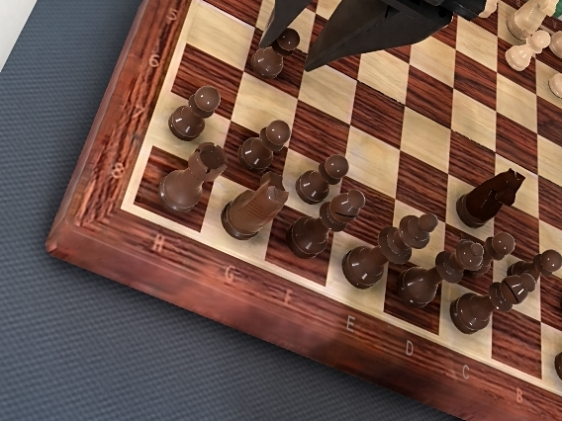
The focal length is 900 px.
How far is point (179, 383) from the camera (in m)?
0.360
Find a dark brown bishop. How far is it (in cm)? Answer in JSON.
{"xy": [502, 298], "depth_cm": 39.5}
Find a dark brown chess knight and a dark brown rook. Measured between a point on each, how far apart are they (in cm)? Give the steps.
Dark brown chess knight: at (242, 223), depth ≈ 36.7 cm
Dark brown rook: at (182, 198), depth ≈ 36.0 cm
Offset in the image plane ≈ 2.6 cm
Depth offset = 36.7 - 36.0 = 0.7 cm
Distance = √(offset in the image plane² + depth offset²) = √(2.6² + 0.7²) = 2.7 cm
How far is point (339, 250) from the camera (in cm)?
40.1
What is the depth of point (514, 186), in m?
0.433
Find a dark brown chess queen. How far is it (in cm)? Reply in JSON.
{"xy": [425, 284], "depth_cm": 39.9}
